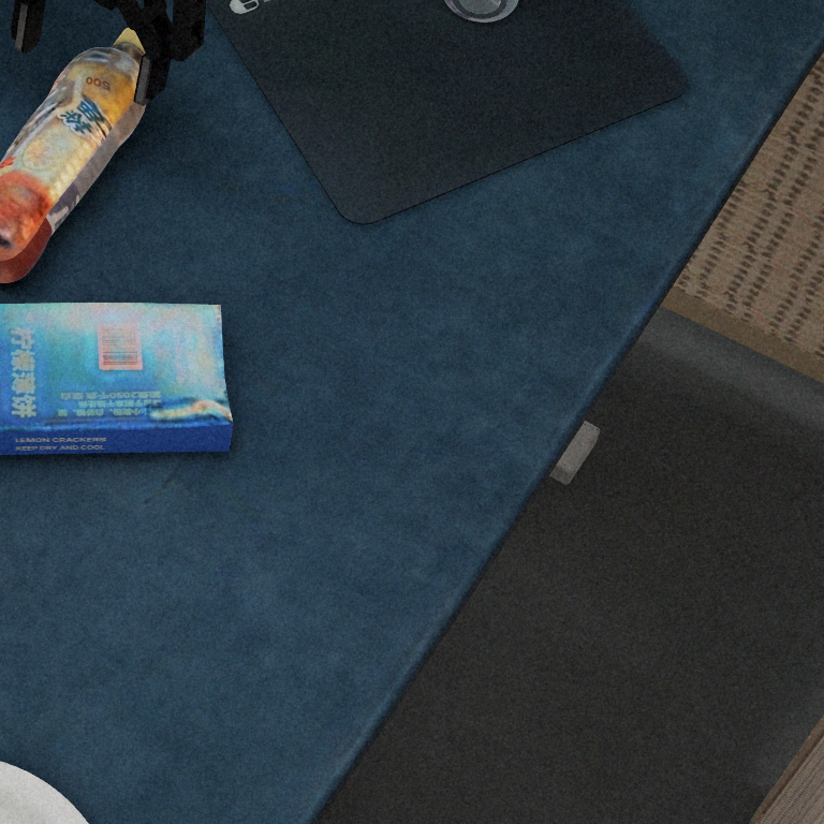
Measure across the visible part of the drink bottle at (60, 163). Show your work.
Real size ≈ 6.0 cm
Edge pixels: (19, 133), (91, 185)
Size in the image = √((91 − 19)² + (185 − 133)²) = 89 px
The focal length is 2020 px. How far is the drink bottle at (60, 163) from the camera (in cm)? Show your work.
Depth = focal length × real size / size in the image = 2020 × 6.0 / 89 = 136.2 cm
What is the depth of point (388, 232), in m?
1.433
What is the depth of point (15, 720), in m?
1.214
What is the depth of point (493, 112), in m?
1.497
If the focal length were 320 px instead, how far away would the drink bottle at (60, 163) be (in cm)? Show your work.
Depth = focal length × real size / size in the image = 320 × 6.0 / 89 = 21.6 cm
